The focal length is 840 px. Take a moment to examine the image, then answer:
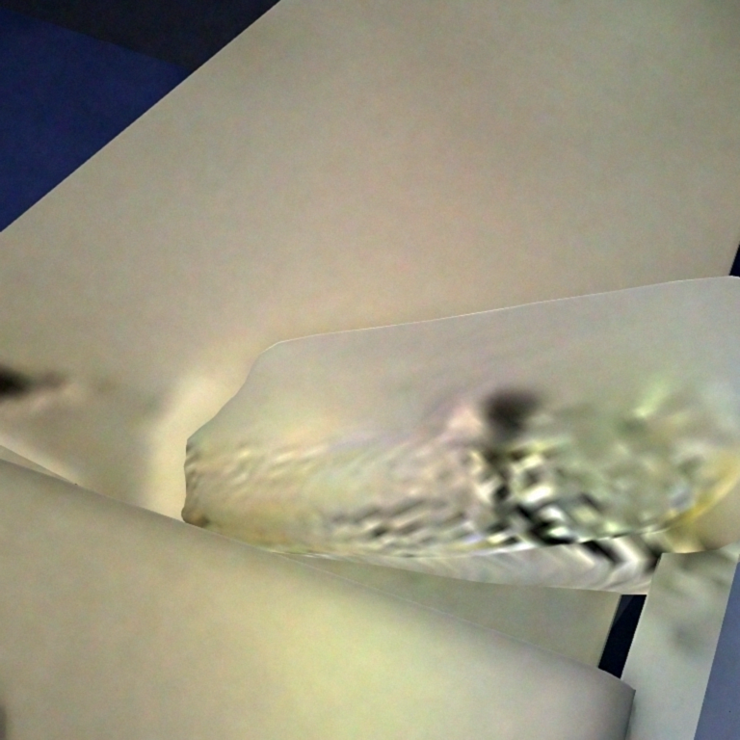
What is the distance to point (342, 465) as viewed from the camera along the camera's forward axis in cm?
33.0

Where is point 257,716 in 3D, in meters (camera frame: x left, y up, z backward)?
(0.032, -0.099, -0.238)

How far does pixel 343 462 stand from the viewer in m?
0.332

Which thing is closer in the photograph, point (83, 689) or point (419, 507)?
point (83, 689)

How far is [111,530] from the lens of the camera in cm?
27.5

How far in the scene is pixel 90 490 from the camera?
29.7 cm

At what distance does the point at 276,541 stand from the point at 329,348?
0.095 meters

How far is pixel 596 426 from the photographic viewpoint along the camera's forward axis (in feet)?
1.023

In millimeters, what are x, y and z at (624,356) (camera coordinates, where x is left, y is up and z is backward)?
(-99, 5, -326)

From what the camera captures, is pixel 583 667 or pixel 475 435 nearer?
pixel 583 667

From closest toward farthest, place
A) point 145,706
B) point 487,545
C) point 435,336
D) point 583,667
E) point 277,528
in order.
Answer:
point 145,706
point 583,667
point 487,545
point 277,528
point 435,336

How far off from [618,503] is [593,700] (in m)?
0.075

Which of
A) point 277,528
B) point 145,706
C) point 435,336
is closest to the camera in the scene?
point 145,706

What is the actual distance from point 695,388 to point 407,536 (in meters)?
0.121

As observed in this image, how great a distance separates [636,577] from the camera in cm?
32.9

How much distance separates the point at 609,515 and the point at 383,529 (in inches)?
3.29

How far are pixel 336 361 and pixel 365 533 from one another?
0.085 meters

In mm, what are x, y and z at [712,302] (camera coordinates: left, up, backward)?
(-137, 27, -333)

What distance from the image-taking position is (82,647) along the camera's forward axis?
0.248 metres

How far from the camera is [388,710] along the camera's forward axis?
0.240 metres

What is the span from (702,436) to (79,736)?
226mm

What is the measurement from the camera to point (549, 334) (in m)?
0.341

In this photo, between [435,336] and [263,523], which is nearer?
[263,523]
